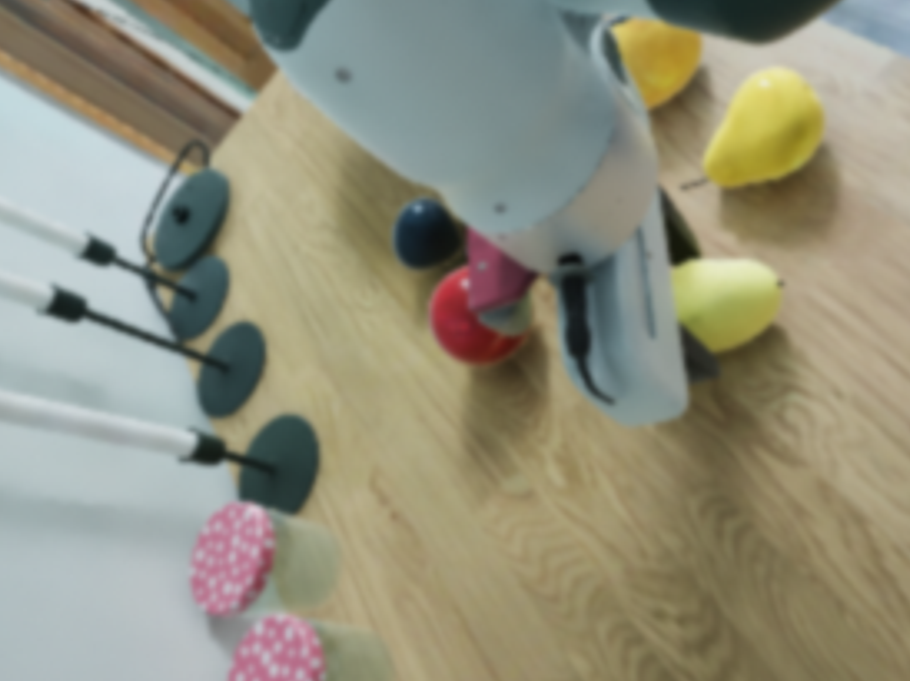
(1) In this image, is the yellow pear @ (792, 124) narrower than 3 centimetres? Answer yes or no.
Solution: no
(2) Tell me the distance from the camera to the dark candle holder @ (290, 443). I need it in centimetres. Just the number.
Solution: 71.0
